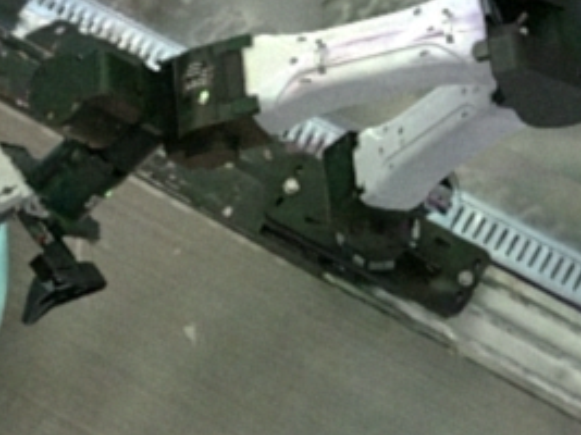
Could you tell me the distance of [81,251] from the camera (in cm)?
175.0

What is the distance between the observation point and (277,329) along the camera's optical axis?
172.7cm

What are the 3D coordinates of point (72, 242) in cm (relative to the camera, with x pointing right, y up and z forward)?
(-19.9, -2.3, 175.3)

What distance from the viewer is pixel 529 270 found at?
1.757m

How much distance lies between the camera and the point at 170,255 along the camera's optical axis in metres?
1.751

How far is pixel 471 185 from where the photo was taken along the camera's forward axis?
1783 mm

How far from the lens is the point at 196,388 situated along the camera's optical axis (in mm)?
1705

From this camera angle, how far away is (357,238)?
1.612 metres

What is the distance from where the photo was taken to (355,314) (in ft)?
5.692

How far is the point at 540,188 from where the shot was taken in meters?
1.784
